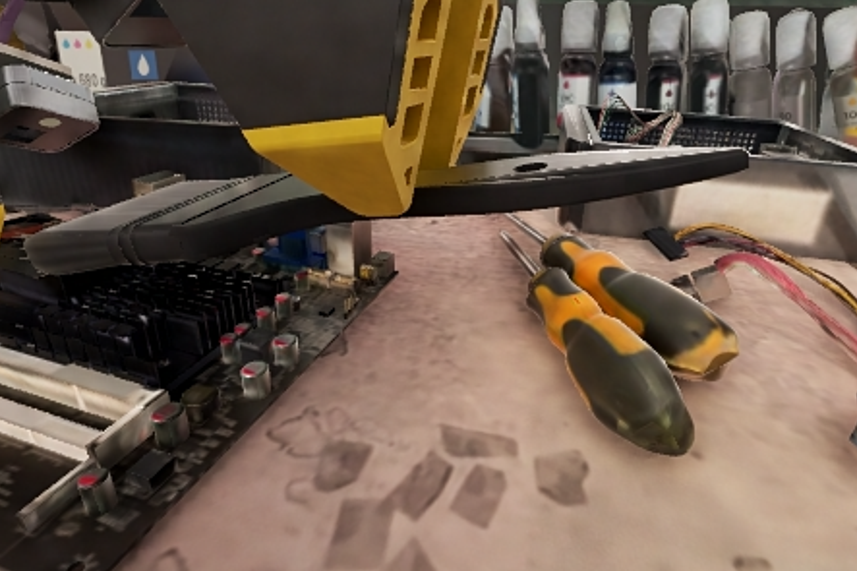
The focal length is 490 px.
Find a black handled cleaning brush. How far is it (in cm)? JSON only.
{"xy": [565, 180], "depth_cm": 11.8}
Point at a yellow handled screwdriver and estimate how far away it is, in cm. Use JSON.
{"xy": [625, 401], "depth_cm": 15.2}
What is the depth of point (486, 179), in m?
0.129
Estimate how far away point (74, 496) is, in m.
0.129
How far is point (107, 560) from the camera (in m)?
0.114
